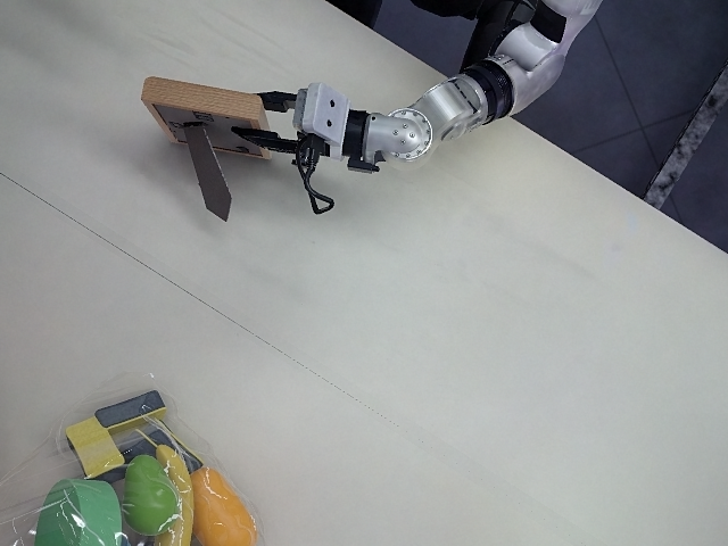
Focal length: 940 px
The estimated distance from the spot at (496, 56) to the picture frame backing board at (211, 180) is 340 mm.
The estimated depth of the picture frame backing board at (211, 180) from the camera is 1041 mm.
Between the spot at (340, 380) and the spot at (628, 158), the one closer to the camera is the spot at (340, 380).
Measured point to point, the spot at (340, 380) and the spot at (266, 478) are 141 mm apart.
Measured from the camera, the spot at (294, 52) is 1167 mm away.
